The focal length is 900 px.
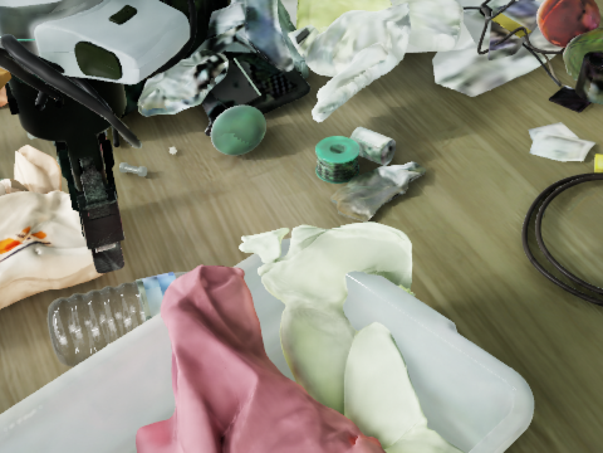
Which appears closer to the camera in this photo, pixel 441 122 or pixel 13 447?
pixel 13 447

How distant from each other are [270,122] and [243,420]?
522mm

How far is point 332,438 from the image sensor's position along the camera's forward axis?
26.20 inches

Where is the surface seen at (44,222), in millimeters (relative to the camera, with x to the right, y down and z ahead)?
(-244, -4, 864)

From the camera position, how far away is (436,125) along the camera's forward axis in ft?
3.542

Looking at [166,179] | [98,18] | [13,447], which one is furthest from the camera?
[166,179]

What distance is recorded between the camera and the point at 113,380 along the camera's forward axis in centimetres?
69.1

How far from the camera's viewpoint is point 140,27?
1.814 feet

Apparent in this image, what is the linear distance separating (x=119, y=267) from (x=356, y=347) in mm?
200

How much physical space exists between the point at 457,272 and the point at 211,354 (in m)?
0.316

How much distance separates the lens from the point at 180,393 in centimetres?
63.8

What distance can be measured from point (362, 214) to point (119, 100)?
1.270 feet

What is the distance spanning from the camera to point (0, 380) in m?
0.792

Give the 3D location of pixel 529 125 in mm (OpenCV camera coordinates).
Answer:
(272, -121, 1075)

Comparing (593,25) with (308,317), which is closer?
(308,317)

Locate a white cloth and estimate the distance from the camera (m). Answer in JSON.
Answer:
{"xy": [368, 33], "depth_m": 1.067}

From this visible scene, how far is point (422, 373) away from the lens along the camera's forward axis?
71.9cm

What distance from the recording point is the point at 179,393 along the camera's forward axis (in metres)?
0.640
